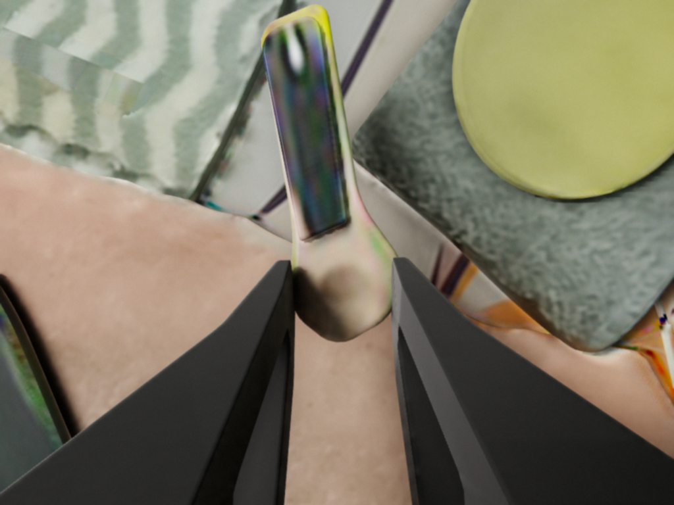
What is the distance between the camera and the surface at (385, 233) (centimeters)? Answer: 16.8cm
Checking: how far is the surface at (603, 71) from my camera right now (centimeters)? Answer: 15.0cm
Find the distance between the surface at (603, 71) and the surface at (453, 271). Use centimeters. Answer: 6.8cm
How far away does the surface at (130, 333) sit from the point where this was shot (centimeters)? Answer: 16.0cm
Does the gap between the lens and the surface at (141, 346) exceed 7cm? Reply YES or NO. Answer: YES
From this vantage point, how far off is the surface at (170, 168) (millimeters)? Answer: 163mm
